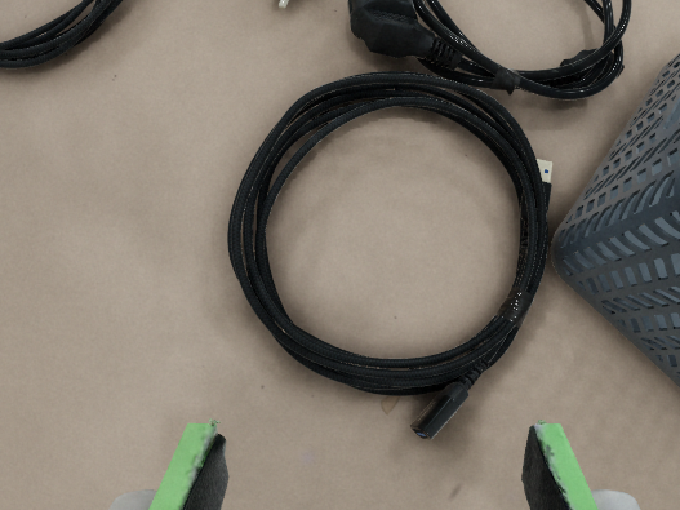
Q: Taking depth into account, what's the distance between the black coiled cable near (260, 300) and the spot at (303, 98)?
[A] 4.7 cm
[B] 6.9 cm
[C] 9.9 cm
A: C
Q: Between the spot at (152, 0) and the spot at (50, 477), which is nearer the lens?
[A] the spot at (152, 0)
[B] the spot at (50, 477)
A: B
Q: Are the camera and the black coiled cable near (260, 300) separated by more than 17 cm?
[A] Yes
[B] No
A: A
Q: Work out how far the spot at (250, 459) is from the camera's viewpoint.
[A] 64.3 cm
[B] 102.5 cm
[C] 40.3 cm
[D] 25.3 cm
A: D
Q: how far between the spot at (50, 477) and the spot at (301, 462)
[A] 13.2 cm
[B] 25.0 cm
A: A
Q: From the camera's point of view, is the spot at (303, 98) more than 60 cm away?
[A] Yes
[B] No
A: B
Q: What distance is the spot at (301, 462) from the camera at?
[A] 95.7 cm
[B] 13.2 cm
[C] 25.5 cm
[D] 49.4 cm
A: C
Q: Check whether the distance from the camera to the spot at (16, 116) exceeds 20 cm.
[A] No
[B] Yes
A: B
